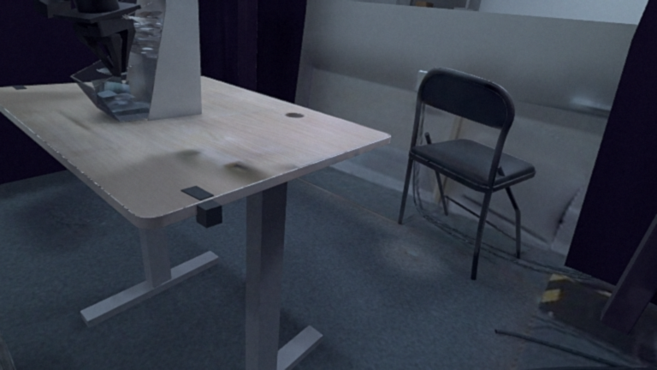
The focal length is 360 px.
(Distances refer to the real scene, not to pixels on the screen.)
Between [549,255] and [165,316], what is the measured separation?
1.75m

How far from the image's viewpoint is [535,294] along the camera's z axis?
1499 mm

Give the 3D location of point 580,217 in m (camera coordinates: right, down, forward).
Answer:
(0.968, 0.123, 1.376)

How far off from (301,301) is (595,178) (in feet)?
3.83

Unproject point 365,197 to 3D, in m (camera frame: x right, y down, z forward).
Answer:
(0.224, 0.075, 2.155)

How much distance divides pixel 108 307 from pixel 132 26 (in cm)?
97.8

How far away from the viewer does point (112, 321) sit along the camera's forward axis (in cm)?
116.0

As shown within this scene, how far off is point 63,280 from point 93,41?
3.624 feet

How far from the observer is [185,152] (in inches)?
24.67

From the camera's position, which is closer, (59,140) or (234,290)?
(59,140)

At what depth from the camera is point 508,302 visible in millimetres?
1434

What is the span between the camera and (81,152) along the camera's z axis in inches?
23.06

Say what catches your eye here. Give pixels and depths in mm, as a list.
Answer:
- black folding chair (460, 100): 1360 mm

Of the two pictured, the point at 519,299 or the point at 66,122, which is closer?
the point at 66,122

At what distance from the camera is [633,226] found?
1.33 m

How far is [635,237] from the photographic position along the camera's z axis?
4.385ft

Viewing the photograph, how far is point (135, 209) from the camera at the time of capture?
1.464 feet
